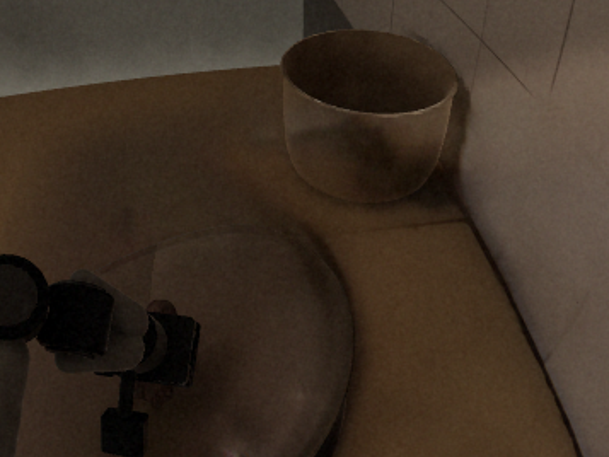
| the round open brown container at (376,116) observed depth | 907mm |
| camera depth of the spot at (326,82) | 1187mm |
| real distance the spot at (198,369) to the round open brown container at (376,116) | 476mm |
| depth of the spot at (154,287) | 775mm |
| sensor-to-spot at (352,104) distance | 1232mm |
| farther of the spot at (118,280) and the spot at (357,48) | the spot at (357,48) |
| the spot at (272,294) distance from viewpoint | 791mm |
